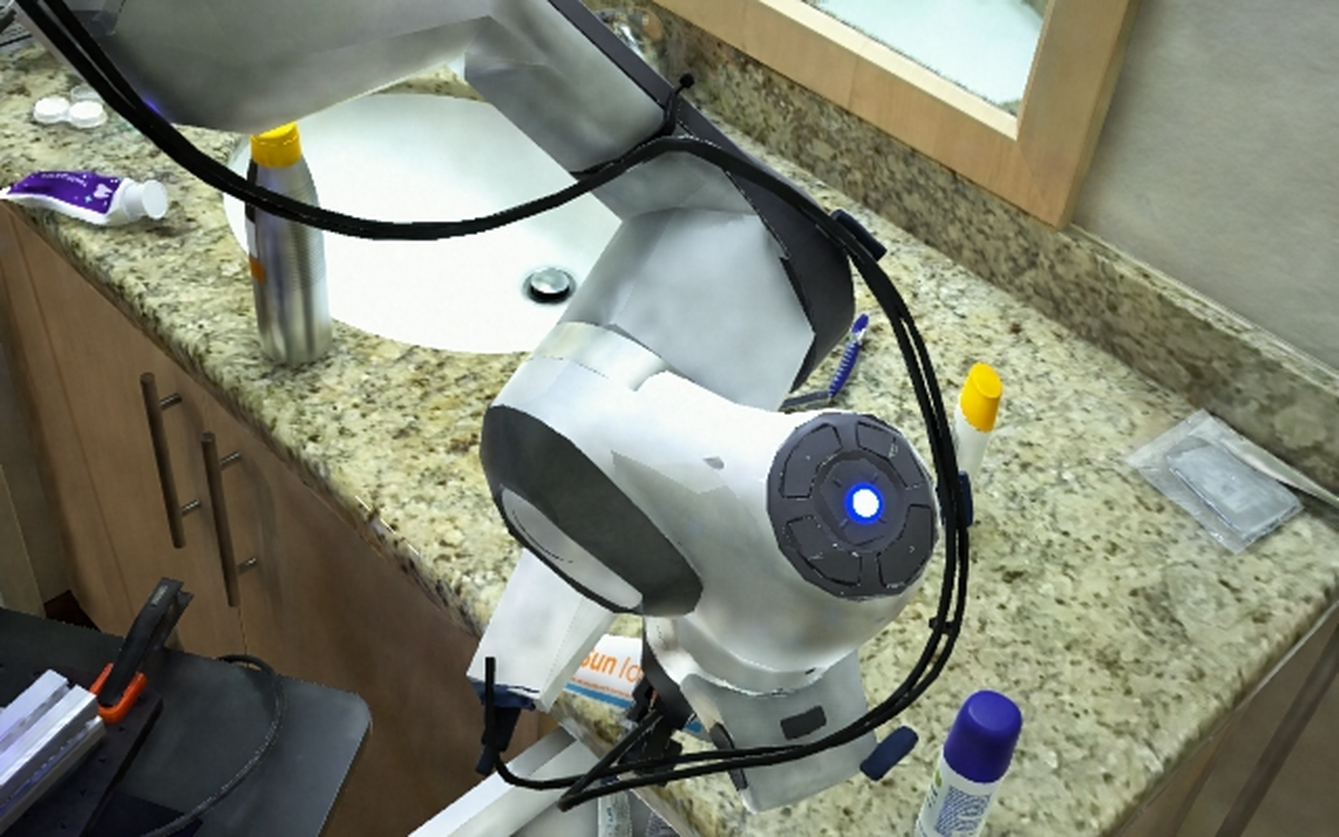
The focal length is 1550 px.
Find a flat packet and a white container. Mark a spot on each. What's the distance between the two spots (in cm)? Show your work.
Flat packet: at (1193, 465), depth ≈ 113.8 cm
White container: at (957, 817), depth ≈ 85.4 cm
Offset across the image ≈ 29.3 cm
Depth offset = 113.8 − 85.4 = 28.4 cm
Total distance = √(offset across the image² + depth offset²) = √(29.3² + 28.4²) = 40.8 cm
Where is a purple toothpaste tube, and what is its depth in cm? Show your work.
Pixel: (107, 206)
Opposite edges: (13, 185), (125, 203)
Apparent size = √((125 − 13)² + (203 − 185)²) = 113 px
Real size ≈ 9.1 cm
Depth = focal length × real size ÷ apparent size = 1550 × 9.1 ÷ 113 = 124.8 cm
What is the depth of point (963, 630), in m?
1.015
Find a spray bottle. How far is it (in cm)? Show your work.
Pixel: (302, 264)
Opposite edges: (253, 285), (328, 278)
Apparent size = √((328 − 253)² + (285 − 278)²) = 75 px
Real size ≈ 5.2 cm
Depth = focal length × real size ÷ apparent size = 1550 × 5.2 ÷ 75 = 107.5 cm
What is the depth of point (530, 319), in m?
1.446
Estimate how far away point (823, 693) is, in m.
0.671
